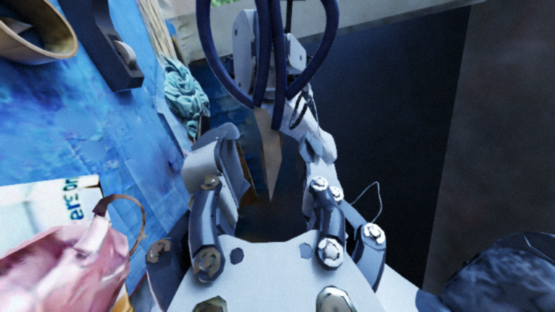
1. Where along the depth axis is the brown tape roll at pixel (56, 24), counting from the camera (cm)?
about 23.3 cm
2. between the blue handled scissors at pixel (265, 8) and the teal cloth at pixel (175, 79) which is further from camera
the teal cloth
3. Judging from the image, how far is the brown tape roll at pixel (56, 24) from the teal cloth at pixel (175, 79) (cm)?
about 28.0 cm
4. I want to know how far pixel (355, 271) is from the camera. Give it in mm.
about 57 mm
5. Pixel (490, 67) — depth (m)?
about 0.906 m
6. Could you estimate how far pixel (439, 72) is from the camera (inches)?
about 41.4 in
